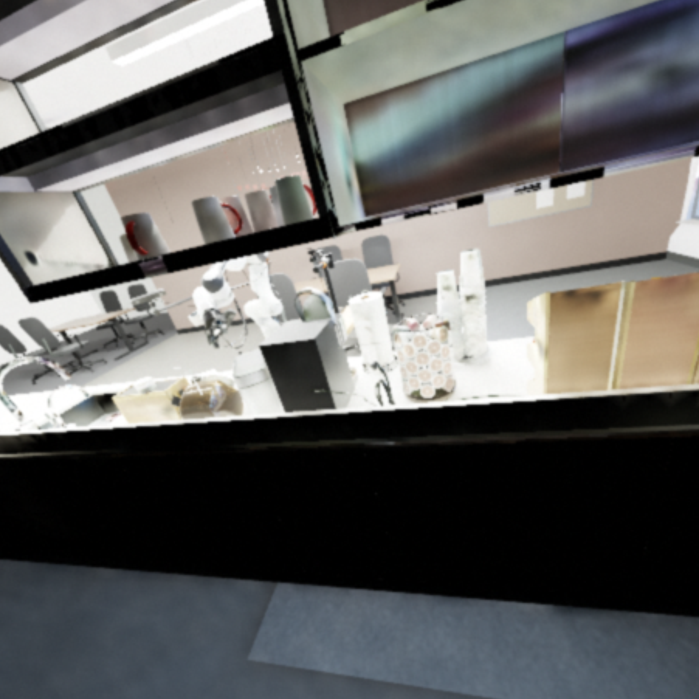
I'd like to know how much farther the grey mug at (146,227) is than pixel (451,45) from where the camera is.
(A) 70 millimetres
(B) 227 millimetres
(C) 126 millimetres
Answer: B
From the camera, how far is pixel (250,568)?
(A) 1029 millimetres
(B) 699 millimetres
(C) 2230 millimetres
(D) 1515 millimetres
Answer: D
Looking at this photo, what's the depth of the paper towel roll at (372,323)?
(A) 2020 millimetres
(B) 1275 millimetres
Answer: B
